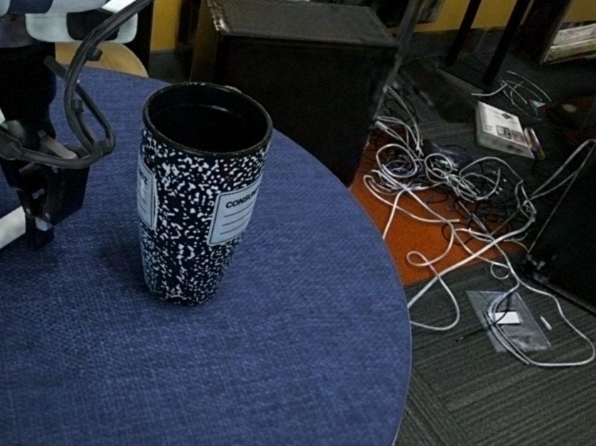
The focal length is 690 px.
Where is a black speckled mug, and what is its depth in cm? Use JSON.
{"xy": [190, 218], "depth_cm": 46.1}
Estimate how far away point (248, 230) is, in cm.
62.0
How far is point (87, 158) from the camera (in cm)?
38.1
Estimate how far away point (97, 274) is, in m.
0.54
